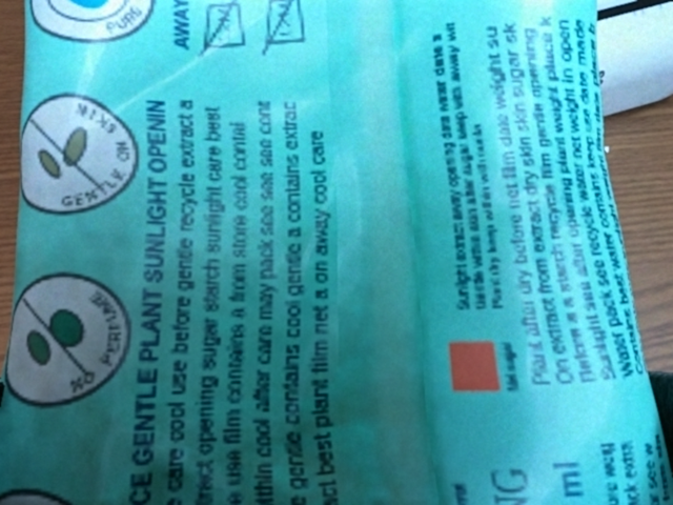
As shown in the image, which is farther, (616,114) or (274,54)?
(616,114)

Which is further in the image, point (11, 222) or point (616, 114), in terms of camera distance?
point (616, 114)

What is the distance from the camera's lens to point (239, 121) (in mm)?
82

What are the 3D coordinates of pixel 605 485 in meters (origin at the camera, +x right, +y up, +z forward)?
(0.025, -0.022, 0.071)

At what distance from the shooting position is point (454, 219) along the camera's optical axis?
0.08m

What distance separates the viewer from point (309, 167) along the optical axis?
0.08 m

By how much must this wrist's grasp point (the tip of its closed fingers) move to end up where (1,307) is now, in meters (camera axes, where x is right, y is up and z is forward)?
(-0.169, -0.004, 0.284)

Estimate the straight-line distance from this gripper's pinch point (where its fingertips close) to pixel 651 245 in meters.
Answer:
0.36

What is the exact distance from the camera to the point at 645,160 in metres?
0.44

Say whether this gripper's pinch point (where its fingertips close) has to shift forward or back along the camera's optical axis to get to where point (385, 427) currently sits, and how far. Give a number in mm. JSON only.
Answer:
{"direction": "back", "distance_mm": 28}

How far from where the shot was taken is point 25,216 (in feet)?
0.25

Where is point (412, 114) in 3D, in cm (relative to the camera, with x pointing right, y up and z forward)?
(0.8, 1.5, 8.4)

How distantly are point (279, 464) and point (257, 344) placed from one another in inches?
0.46

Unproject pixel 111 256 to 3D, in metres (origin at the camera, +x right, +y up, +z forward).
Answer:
(-0.022, 0.000, 0.074)

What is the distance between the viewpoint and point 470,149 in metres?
0.08

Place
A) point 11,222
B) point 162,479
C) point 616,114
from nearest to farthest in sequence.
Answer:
1. point 162,479
2. point 11,222
3. point 616,114

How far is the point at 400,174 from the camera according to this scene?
82 millimetres

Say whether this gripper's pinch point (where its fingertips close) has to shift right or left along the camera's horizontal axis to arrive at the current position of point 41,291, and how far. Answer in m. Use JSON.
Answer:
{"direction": "left", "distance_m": 0.029}

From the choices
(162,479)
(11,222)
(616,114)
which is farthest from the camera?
(616,114)

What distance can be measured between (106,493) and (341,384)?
0.078 ft

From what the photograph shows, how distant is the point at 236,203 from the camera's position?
79 mm

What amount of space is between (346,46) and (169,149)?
0.075ft

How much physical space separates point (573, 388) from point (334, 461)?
0.079ft

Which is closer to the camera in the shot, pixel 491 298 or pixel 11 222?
pixel 491 298

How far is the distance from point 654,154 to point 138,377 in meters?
0.42

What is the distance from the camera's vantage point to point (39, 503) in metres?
0.07

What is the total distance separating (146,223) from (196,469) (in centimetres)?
2.4
